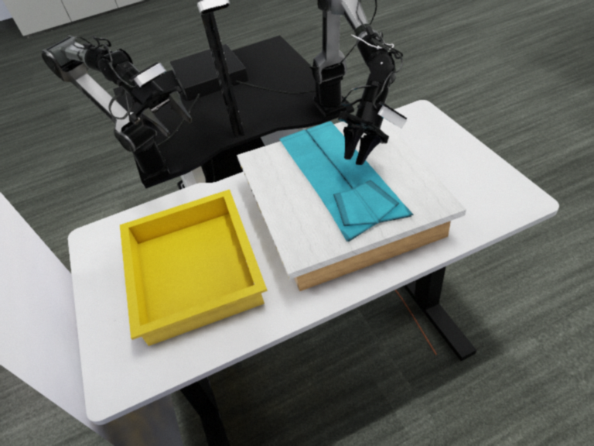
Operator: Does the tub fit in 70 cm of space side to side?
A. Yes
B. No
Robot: A. Yes
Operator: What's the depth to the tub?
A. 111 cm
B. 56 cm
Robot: A. 111 cm
